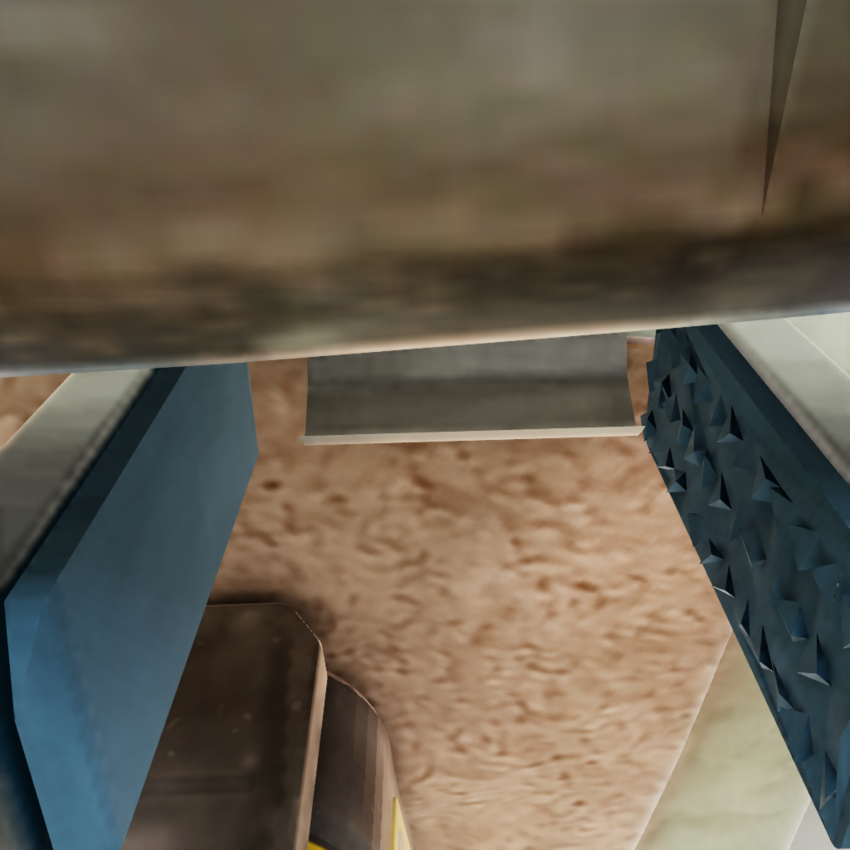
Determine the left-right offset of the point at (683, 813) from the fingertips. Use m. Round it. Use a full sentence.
Centering the tool tip on the point at (683, 813) calls for a sideways translation of 0.06 meters right.
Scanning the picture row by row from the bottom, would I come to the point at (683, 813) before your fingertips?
Yes.
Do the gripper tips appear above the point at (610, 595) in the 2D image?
Yes.
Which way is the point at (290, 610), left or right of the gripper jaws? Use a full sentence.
With the gripper as reference, the point at (290, 610) sits to the left.
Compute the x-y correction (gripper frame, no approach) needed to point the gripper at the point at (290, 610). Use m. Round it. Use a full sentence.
To line the gripper up with the point at (290, 610) in its own frame, it should move 0.03 meters left and 0.06 meters down.
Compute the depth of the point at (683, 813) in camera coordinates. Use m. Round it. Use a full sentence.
From the lens, the point at (683, 813) is about 0.21 meters away.
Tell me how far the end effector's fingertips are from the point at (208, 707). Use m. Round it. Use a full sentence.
The separation between the fingertips and the point at (208, 707) measures 0.08 meters.
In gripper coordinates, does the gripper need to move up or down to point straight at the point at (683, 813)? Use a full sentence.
In gripper coordinates, the vertical direction toward the point at (683, 813) is down.
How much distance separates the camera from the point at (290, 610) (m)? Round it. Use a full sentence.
From where the picture was taken, the point at (290, 610) is about 0.16 meters away.
